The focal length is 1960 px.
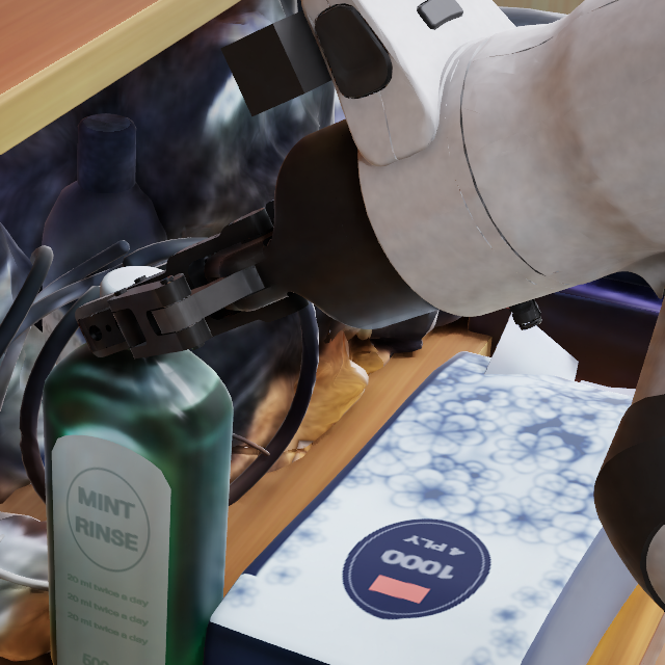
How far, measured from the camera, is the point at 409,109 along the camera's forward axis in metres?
0.631

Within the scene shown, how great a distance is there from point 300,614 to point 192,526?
2.71 inches

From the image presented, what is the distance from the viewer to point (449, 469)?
3.081 ft

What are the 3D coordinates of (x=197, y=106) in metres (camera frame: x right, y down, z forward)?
(-0.067, -0.113, 0.981)

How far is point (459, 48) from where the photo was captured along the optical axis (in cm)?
64.8

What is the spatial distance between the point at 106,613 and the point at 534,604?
0.182m

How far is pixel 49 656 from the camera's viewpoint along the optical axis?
2.938 feet

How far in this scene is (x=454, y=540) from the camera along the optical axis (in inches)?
34.89

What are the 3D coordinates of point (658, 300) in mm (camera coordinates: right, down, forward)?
(193, -19, 1164)

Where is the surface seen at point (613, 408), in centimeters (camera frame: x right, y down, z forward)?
(14.4, 3.9, 100.2)

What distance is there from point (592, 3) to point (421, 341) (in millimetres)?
573

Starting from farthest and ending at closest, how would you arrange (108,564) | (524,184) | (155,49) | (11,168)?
(11,168) > (108,564) > (155,49) > (524,184)

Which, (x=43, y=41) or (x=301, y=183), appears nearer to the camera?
(x=43, y=41)

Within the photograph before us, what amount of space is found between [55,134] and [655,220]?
1.663 ft

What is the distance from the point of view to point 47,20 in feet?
2.096

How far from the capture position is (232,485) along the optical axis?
1014 mm

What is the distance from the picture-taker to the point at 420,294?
2.157 ft

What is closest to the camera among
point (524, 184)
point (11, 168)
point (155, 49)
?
point (524, 184)

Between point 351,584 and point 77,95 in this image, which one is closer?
point 77,95

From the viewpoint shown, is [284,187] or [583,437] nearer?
[284,187]

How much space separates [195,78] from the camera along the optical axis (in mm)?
985

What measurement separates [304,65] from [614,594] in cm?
41.3

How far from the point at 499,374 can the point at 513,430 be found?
63mm
